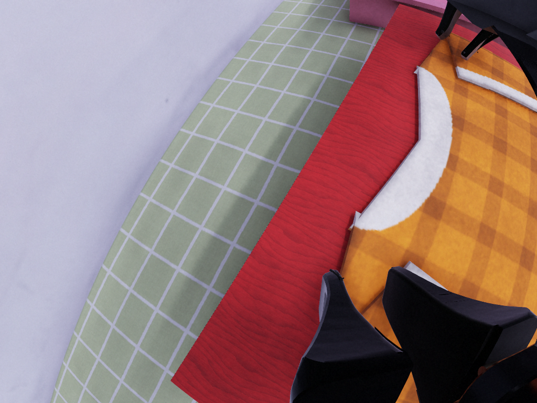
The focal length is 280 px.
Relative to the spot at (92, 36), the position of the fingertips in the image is lower.
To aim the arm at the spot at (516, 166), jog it 14.7 cm to the right and 5.4 cm up.
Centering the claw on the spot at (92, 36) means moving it 19.4 cm to the left and 15.8 cm up.
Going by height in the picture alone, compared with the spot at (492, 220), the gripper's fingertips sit lower.
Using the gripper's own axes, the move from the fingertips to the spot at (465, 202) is 8.7 cm to the right, 2.7 cm up and 3.8 cm forward.
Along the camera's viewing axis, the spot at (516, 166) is 14.9 cm out.
